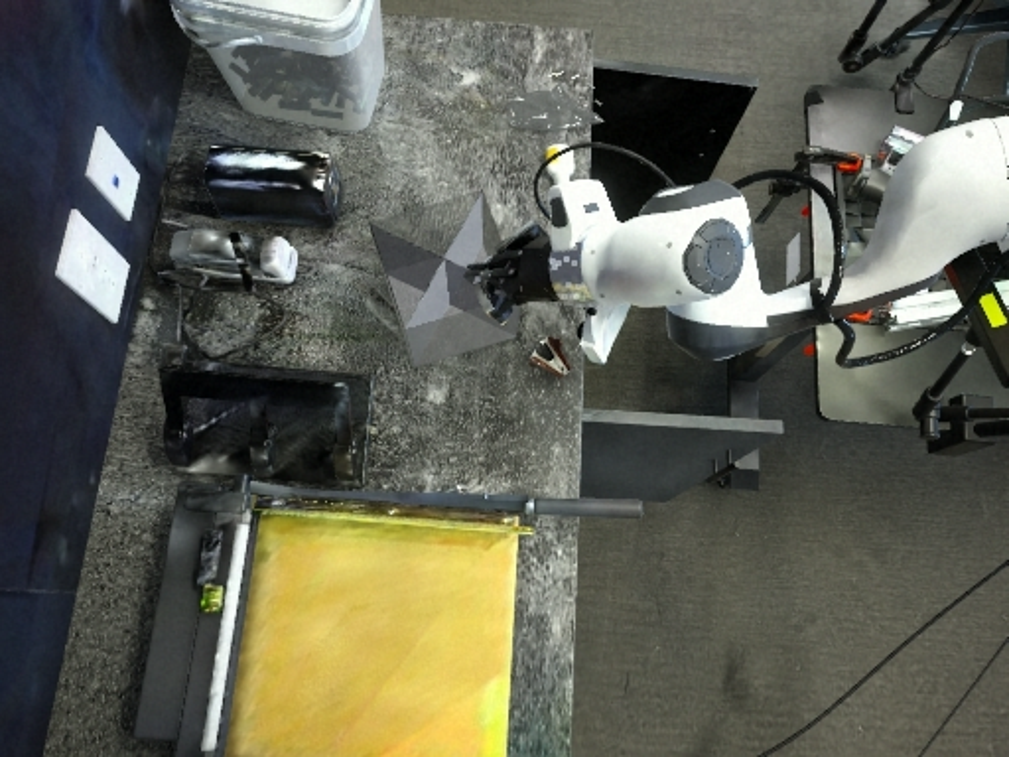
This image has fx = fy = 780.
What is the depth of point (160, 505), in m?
1.011
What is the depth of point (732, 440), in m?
1.166
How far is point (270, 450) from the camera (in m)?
0.989
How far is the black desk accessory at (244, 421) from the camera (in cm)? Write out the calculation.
Real span ~ 26.0 cm
Edges: (165, 415), (378, 432)
Apparent span = sqrt((378 - 165)**2 + (432 - 415)**2) = 214 px
Distance from the camera = focal length * real span / apparent span = 780 * 26.0 / 214 = 94.8 cm
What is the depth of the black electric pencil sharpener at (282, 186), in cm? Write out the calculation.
Real span ~ 18.6 cm
Edges: (203, 179), (342, 192)
Apparent span = sqrt((342 - 203)**2 + (192 - 179)**2) = 140 px
Distance from the camera = focal length * real span / apparent span = 780 * 18.6 / 140 = 103.6 cm
